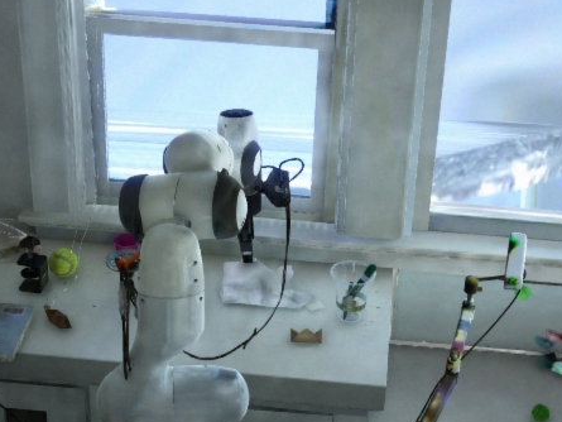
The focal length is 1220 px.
Question: Range to the window sill at (310, 231)?
Answer: ~9.0ft

Question: Give me the range from the camera to the white tissue at (244, 279).
Answer: ~8.7ft

Question: Is the camera more than 4ft away from the spot at pixel (56, 92)? (yes/no)
Answer: Yes

